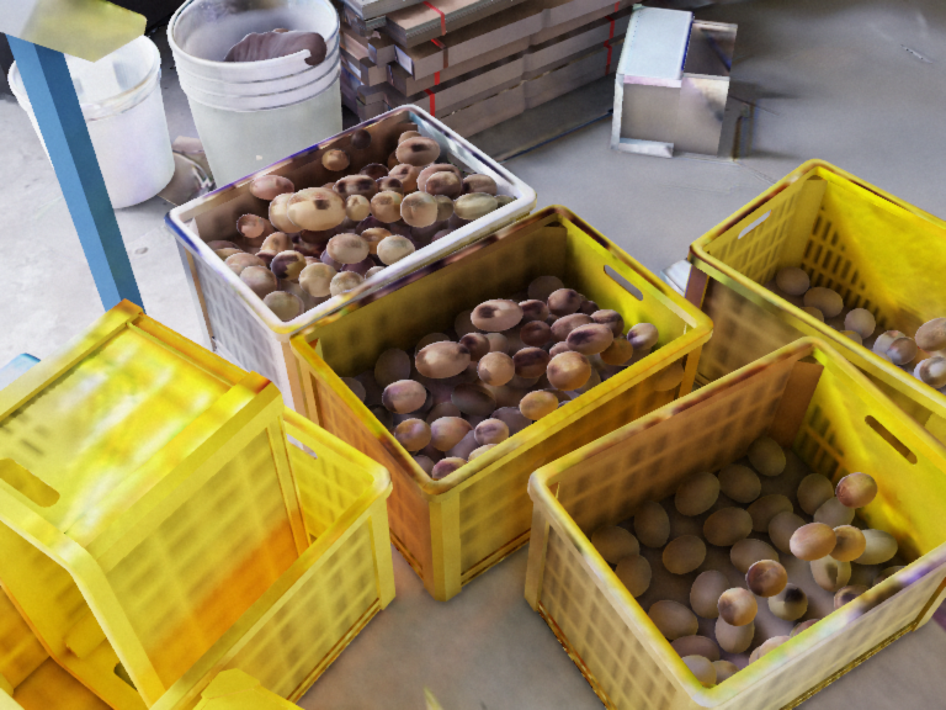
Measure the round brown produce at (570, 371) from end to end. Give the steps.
True size ≈ 6.0 cm
Edge pixels: (546, 371), (590, 371)
Apparent size = 590 - 546 = 44 px
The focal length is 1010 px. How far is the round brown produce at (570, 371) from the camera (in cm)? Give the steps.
Depth = focal length × true size / apparent size = 1010 × 6.0 / 44 = 137.7 cm
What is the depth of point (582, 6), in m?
2.11
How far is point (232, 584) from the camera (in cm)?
118.7
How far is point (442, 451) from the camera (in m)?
1.42
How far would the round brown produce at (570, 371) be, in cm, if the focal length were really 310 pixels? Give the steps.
Depth = focal length × true size / apparent size = 310 × 6.0 / 44 = 42.3 cm
